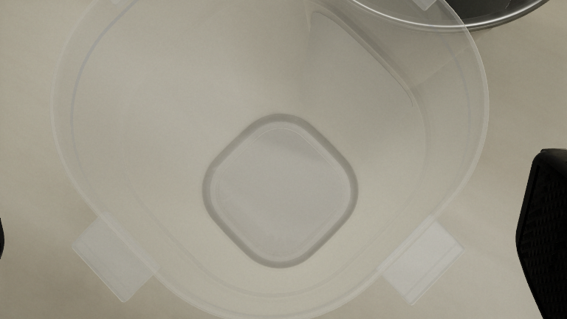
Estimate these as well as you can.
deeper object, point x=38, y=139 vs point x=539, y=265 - point x=38, y=139
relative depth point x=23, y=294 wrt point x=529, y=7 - 4.5 inches
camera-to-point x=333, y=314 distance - 11.2 inches
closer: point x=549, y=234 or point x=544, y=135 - point x=549, y=234
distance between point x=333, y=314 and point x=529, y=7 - 6.2 inches
